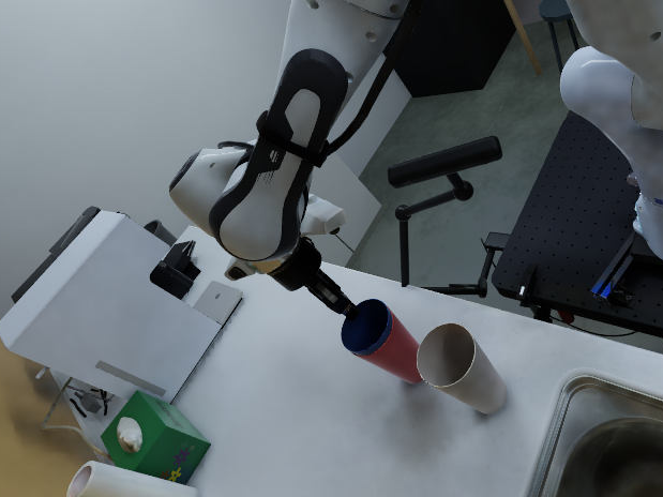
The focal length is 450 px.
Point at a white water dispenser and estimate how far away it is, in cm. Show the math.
Location: (111, 334)
Opposite edges: (46, 270), (189, 374)
Size in the image = sqrt((189 - 46)^2 + (374 - 270)^2) = 177 px
Actual size: about 40.8 cm
Distance = focal length * actual size / size in the image = 450 * 40.8 / 177 = 103.7 cm
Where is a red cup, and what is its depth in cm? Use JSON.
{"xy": [406, 349], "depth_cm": 73.6}
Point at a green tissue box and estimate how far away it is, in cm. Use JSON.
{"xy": [144, 449], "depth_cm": 88.3}
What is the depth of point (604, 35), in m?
0.49
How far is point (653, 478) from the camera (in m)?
0.69
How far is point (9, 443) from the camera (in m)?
0.88
